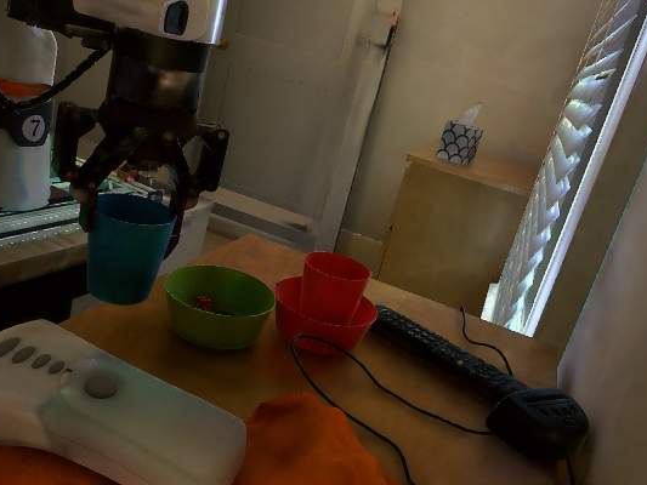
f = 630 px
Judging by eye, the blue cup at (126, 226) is 0.518 meters from the camera.
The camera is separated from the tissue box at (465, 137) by 2.149 meters.
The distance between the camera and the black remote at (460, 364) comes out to 0.685 meters.
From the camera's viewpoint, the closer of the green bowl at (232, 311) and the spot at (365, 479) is the spot at (365, 479).
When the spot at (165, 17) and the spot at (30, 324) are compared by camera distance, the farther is the spot at (165, 17).
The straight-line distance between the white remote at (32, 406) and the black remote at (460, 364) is 0.509 meters.
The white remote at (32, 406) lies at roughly 0.259 meters from the camera.
